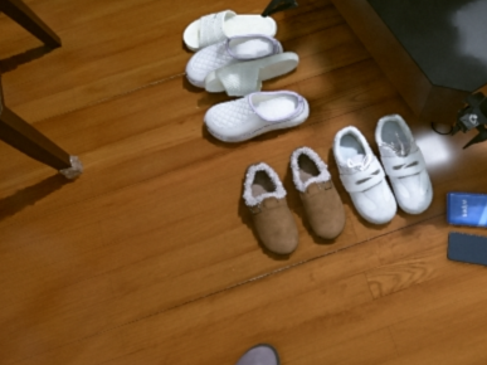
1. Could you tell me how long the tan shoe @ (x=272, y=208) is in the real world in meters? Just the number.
0.24
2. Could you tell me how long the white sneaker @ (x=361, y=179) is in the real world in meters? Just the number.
0.25
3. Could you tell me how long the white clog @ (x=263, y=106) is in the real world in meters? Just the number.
0.27
